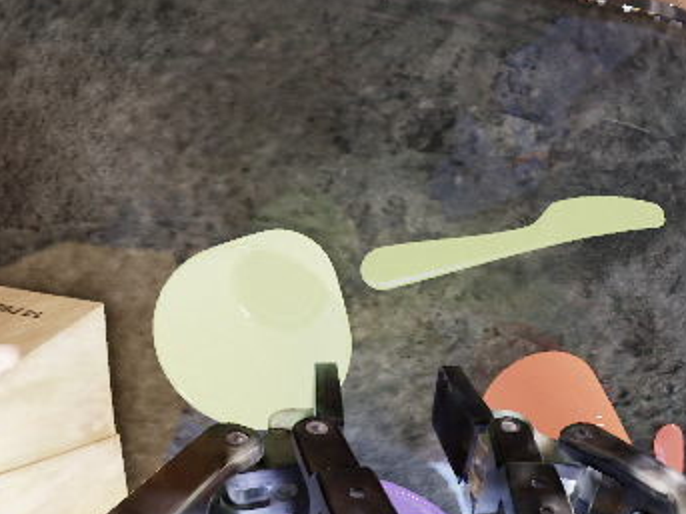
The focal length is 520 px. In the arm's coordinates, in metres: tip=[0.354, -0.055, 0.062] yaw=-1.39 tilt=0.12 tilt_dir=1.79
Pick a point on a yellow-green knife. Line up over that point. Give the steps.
Yellow-green knife: at (413, 269)
Spot straight below the gripper: (376, 289)
Error right in the image ≈ 0.017 m
Error up in the image ≈ 0.014 m
Image right, in the arm's axes = (cos(yaw), sin(yaw)) = (cos(-1.39), sin(-1.39)) = (0.180, -0.984)
Image up, in the arm's axes = (-sin(yaw), cos(yaw)) = (0.984, 0.180)
Move = error right * image right + error up * image up = 0.017 * (0.180, -0.984) + 0.014 * (0.984, 0.180) = (0.017, -0.014) m
Goal = tip + move = (0.354, -0.055) + (0.017, -0.014) = (0.371, -0.069) m
Length of the move = sqrt(0.017^2 + (-0.014)^2) = 0.022 m
Already lined up (within 0.02 m)? 0.022 >= 0.02, so no
